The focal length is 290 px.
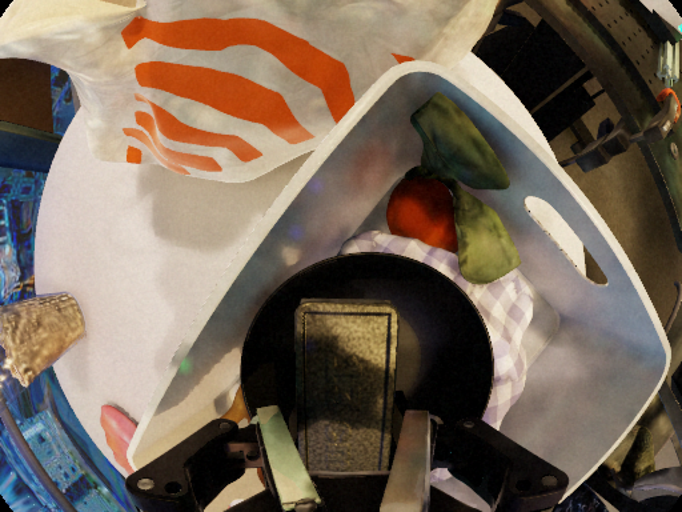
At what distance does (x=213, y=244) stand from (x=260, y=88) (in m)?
0.20

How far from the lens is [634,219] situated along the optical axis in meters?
0.86

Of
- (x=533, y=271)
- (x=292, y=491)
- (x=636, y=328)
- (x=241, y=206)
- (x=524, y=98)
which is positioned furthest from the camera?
(x=524, y=98)

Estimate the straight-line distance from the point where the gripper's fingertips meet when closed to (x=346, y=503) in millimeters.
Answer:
91

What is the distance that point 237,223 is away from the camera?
0.984 feet

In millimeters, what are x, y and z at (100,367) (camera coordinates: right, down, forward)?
(-421, 195, 350)

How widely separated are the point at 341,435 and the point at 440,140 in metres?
0.16

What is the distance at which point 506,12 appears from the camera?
0.784 ft

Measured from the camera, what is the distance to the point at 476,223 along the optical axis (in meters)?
0.19

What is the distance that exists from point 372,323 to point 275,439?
0.07 meters

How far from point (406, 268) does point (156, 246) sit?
0.31 metres

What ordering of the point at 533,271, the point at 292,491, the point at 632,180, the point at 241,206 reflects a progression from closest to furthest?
the point at 292,491 < the point at 533,271 < the point at 241,206 < the point at 632,180

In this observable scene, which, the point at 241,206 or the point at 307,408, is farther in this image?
the point at 241,206

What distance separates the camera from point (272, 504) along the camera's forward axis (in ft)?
0.20

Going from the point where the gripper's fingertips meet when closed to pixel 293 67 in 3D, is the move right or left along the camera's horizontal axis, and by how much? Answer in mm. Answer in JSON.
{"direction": "left", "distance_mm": 30}

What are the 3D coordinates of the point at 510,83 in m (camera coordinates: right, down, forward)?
(0.297, -0.301, 0.375)

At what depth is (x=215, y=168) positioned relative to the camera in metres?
0.23

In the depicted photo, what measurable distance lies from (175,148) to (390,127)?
165mm

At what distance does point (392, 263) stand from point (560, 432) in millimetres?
222

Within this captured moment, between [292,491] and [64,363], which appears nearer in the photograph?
[292,491]

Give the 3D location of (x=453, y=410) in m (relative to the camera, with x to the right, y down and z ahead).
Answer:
(0.086, 0.118, 0.187)

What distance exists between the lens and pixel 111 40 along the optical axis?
3.24 inches

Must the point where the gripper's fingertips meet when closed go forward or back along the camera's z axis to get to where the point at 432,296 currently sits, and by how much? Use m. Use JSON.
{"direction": "forward", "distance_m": 0.055}

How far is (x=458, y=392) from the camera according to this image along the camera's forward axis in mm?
191

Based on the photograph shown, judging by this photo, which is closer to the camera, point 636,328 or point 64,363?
point 636,328

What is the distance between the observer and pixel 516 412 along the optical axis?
0.766ft

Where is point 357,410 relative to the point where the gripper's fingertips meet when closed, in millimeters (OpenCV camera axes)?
(6, -8, -22)
